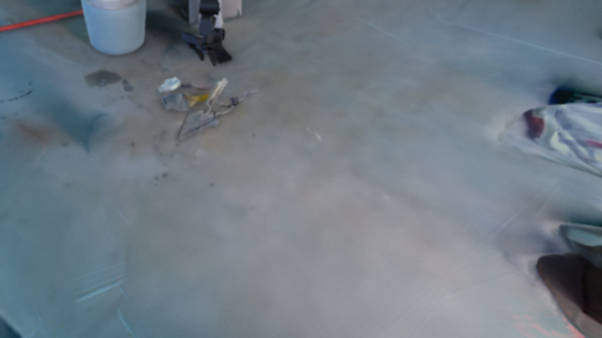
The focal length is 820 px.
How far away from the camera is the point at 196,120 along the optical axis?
3.36 m

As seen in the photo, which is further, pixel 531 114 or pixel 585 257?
pixel 531 114

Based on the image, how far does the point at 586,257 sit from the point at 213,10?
67.51 inches

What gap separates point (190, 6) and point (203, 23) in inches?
23.98

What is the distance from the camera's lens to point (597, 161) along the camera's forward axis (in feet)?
10.77

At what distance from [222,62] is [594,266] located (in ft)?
5.86

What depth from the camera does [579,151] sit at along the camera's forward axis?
3.31 meters

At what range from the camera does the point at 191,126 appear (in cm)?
333.2

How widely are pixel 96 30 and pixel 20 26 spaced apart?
430mm

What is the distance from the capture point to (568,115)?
3.39 m

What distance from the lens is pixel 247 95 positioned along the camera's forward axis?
3513 mm

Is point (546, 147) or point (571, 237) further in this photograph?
point (546, 147)

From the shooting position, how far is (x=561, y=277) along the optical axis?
2.87m

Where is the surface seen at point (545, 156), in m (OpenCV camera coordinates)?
(1.003, -0.052, 3.349)

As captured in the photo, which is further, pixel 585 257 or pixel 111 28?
pixel 111 28

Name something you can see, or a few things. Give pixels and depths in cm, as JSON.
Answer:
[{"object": "red pipe", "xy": [70, 13], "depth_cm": 382.1}]

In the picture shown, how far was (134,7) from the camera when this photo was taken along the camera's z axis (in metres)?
3.51

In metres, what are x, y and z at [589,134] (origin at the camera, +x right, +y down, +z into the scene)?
(1.171, -0.139, 3.311)
